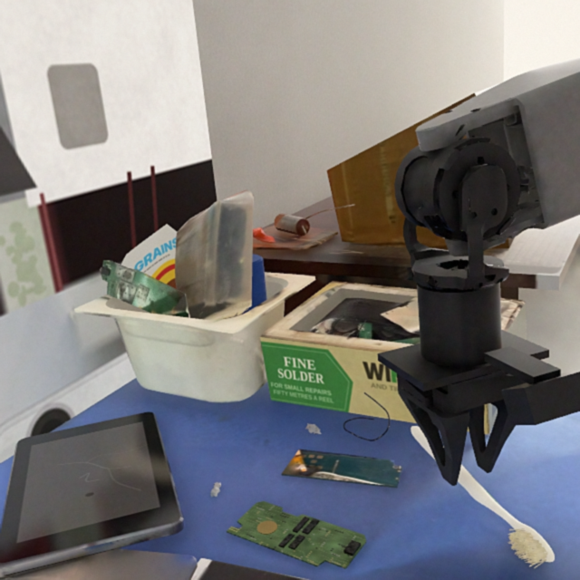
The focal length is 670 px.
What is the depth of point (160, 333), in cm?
67.8
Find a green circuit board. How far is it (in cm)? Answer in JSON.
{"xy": [304, 537], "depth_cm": 47.4}
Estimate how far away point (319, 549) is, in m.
0.46
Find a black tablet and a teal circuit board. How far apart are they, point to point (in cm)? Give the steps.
Black tablet: at (84, 468), depth ≈ 56.4 cm
Teal circuit board: at (356, 466), depth ≈ 55.4 cm
Offset across the image ≈ 22.9 cm
Depth offset = 56.4 - 55.4 = 1.0 cm
Straight-line distance = √(offset across the image² + depth offset²) = √(22.9² + 1.0²) = 22.9 cm
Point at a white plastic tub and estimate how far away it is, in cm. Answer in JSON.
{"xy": [171, 364], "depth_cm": 69.0}
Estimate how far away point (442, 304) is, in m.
0.45
